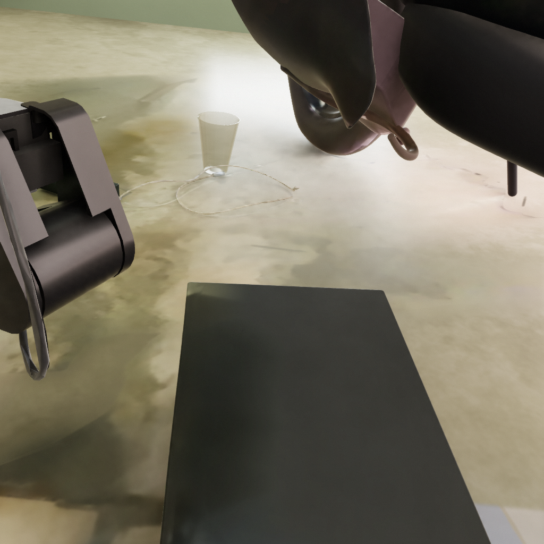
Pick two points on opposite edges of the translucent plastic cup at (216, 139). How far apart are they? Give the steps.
Real span ≈ 7.1 cm
Opposite edges: (200, 141), (235, 137)
Span in the image = √((235 − 200)² + (141 − 137)²) = 35 px
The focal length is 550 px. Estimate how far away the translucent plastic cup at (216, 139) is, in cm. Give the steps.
Depth = focal length × real span / span in the image = 550 × 7.1 / 35 = 111.6 cm
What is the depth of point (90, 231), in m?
0.353
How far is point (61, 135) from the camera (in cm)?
33.5
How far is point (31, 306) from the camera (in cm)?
28.3
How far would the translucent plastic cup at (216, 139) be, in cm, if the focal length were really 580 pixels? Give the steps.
Depth = focal length × real span / span in the image = 580 × 7.1 / 35 = 117.7 cm
